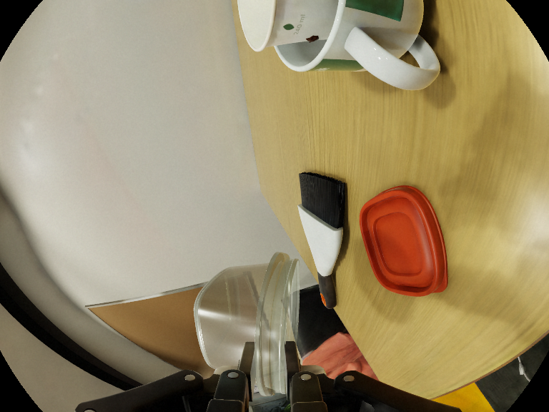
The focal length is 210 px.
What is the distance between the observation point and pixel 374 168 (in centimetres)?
21.0

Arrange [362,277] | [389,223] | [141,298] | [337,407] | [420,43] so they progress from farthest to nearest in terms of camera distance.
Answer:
[141,298] → [362,277] → [389,223] → [420,43] → [337,407]

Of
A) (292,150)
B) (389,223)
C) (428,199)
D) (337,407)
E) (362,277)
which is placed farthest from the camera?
(292,150)

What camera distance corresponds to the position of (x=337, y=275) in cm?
37.7

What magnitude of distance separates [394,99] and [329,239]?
0.212 meters

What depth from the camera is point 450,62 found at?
8.5cm

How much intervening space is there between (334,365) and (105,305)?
138.9 cm

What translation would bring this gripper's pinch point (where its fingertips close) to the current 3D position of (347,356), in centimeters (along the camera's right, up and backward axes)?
(19.9, -31.4, -34.3)

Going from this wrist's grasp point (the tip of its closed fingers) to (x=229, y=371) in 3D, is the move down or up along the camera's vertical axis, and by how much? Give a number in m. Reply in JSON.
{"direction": "up", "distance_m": 0.020}

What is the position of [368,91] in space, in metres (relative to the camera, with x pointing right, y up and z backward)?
(0.094, 0.115, -0.178)

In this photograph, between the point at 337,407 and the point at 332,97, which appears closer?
the point at 337,407

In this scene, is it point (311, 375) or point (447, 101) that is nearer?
point (311, 375)

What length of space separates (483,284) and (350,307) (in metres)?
0.282

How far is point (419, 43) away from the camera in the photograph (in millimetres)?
90

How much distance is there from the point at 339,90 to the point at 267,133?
0.378 m

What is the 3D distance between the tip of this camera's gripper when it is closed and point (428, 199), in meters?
0.170

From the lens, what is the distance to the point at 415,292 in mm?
165

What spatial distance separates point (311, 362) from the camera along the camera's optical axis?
52.0 cm

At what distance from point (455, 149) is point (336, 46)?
0.108 meters

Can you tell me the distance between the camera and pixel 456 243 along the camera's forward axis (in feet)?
0.413

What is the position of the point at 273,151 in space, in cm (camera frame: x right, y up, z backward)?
(-0.3, 15.0, -57.9)

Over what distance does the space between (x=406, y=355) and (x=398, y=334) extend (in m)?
0.037

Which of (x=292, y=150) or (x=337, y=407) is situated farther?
(x=292, y=150)

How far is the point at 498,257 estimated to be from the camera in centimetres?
8.6

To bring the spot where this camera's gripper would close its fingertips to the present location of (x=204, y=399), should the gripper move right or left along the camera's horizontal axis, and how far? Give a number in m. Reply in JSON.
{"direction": "left", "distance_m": 0.028}

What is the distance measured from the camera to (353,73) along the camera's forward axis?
18.7cm

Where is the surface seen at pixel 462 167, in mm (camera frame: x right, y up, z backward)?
(134, 28, -108)
